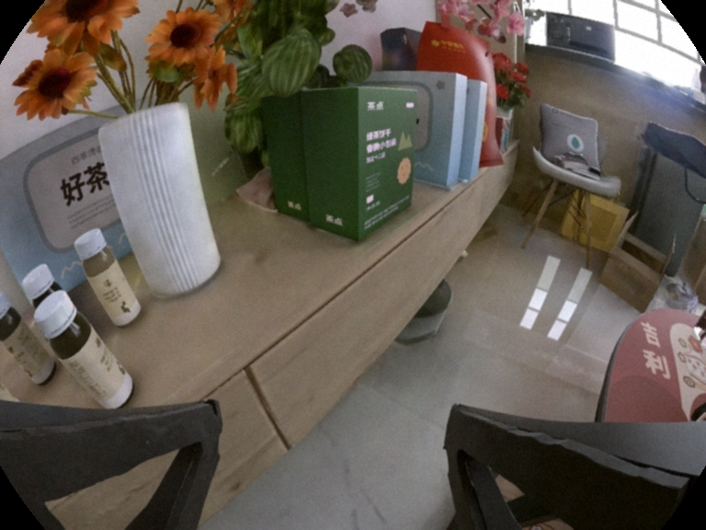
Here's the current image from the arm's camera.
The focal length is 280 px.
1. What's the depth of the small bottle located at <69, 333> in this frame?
4.4 inches
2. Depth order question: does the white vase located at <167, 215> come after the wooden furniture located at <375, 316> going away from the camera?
no
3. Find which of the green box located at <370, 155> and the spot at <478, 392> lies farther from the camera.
the spot at <478, 392>
